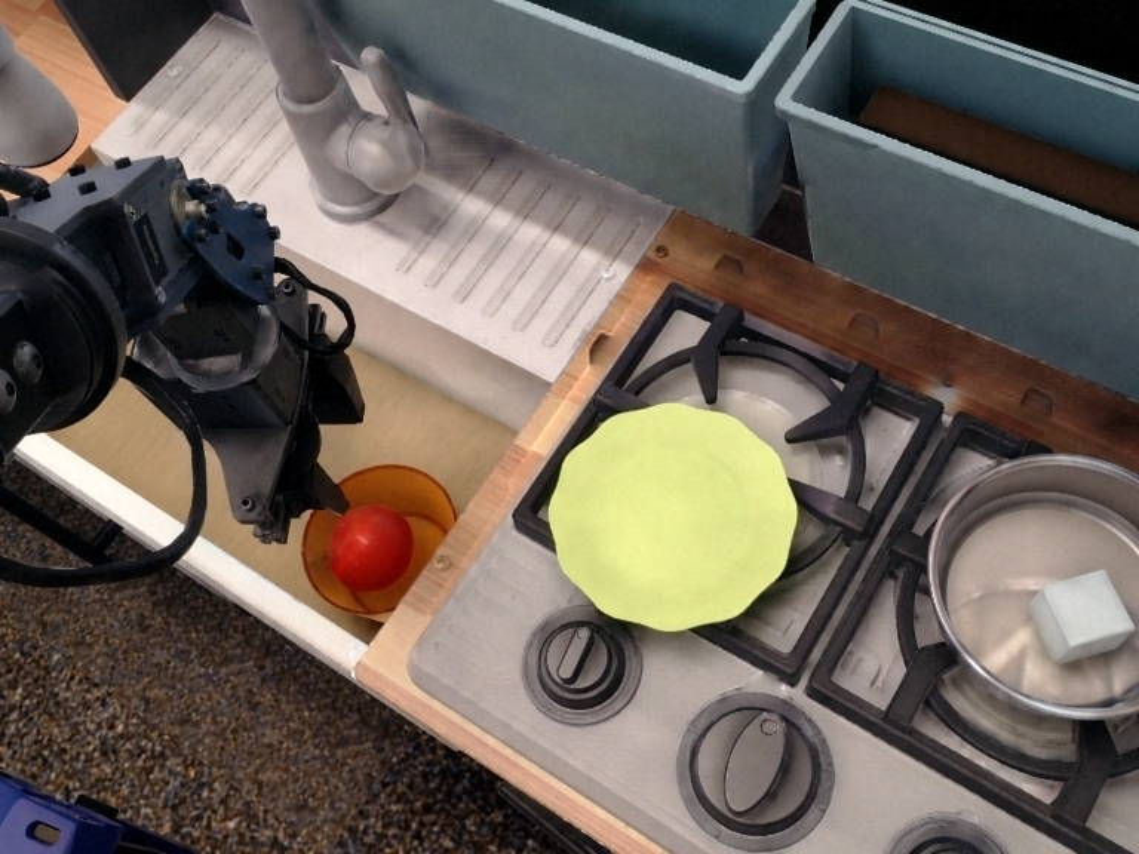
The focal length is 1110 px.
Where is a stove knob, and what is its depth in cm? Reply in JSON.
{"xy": [740, 758], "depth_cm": 40.8}
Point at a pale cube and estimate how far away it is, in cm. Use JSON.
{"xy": [1080, 610], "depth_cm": 39.2}
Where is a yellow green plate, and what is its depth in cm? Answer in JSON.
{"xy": [656, 498], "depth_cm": 45.4}
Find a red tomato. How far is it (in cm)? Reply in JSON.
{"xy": [380, 543], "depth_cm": 55.4}
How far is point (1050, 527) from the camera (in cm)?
43.0
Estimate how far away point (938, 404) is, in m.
0.472
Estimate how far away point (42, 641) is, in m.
1.089
